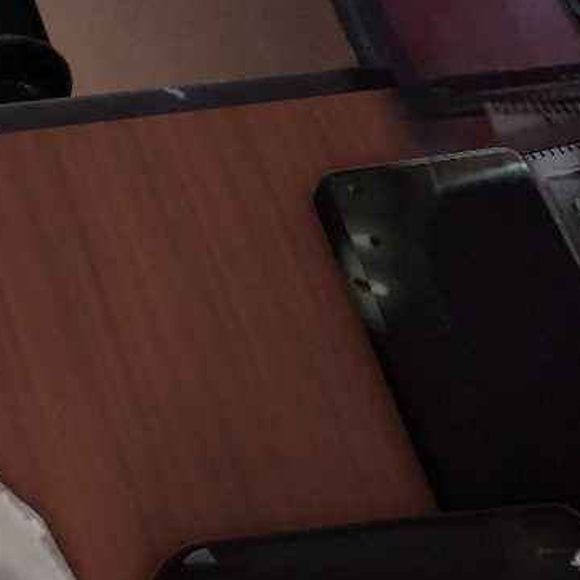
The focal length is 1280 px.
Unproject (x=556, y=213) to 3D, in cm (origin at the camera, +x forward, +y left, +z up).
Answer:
(86.2, -18.2, 5.2)

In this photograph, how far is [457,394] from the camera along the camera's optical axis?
0.760 meters

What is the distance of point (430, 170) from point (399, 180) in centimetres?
2.4

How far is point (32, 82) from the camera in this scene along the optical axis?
104.3 centimetres

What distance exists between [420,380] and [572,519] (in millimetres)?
117

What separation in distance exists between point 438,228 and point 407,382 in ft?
0.365

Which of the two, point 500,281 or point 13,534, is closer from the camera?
point 13,534

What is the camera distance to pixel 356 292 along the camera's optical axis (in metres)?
0.783

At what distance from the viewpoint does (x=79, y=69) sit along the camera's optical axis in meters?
1.958

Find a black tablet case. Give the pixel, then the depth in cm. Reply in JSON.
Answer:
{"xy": [567, 414], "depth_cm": 77.1}

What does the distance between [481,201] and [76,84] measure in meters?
1.228

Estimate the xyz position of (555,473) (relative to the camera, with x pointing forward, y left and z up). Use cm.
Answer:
(75.1, -15.5, -10.7)

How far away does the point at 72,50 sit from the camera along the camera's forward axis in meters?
1.972

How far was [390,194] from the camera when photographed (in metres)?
0.814

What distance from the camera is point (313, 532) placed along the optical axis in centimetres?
66.9

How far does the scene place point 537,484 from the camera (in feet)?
2.443
